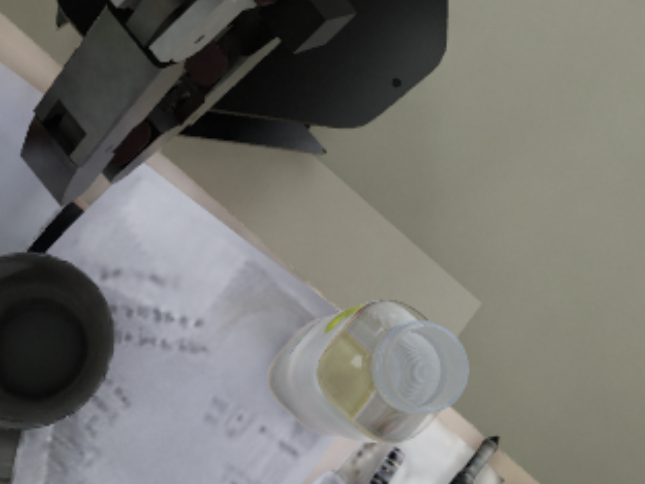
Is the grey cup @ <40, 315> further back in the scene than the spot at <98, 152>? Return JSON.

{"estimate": true}

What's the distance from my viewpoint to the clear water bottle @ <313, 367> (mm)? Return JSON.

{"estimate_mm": 433}

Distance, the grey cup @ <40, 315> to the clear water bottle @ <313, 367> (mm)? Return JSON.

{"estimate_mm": 179}

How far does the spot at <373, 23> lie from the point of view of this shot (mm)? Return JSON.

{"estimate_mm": 1153}

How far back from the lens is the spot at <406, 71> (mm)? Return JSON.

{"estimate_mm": 1154}

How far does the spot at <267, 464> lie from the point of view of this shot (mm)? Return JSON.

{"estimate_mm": 532}

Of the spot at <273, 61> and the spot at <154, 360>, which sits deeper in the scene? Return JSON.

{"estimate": "spot at <273, 61>"}

